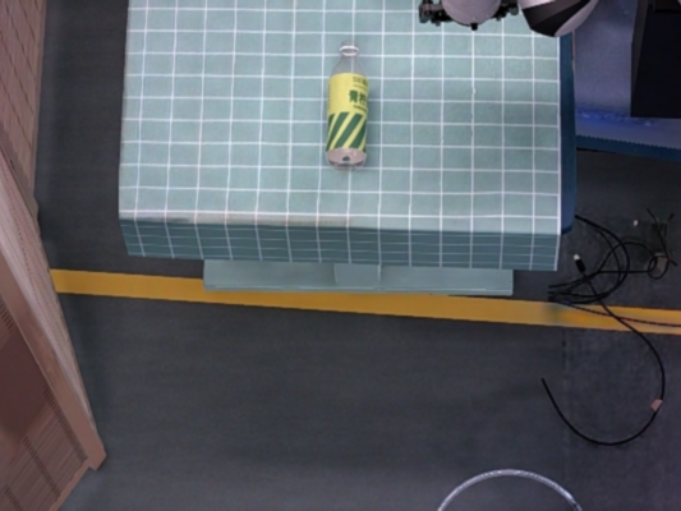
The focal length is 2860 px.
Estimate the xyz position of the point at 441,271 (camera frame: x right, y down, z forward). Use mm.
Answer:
(182, 29, 5160)

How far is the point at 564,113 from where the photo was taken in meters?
4.482

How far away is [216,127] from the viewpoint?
4.489 m

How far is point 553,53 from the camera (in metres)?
4.518

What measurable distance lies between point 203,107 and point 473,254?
1.587 ft

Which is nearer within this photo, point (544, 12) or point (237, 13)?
point (544, 12)

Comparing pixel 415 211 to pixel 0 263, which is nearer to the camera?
pixel 0 263

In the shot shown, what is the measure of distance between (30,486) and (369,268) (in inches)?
29.03

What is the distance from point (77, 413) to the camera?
4.807 m

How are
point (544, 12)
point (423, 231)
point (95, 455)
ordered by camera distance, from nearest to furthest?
point (544, 12) < point (423, 231) < point (95, 455)

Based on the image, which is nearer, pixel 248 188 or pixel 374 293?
pixel 248 188

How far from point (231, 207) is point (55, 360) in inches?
15.69

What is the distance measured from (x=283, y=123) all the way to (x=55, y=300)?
789 millimetres

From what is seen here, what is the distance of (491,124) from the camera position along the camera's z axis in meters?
4.477

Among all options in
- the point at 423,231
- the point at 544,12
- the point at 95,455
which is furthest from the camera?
the point at 95,455

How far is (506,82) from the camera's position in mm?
4502

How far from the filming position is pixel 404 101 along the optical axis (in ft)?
14.747

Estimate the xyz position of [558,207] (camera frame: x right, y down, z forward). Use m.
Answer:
(0.338, -0.074, 4.421)

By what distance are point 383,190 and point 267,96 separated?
24.5 cm

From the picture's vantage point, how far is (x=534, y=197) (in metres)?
4.428

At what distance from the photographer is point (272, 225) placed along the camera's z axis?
14.521ft

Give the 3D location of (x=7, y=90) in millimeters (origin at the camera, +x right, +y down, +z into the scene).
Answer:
(-583, -289, 4992)

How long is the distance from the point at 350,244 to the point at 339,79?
0.260m
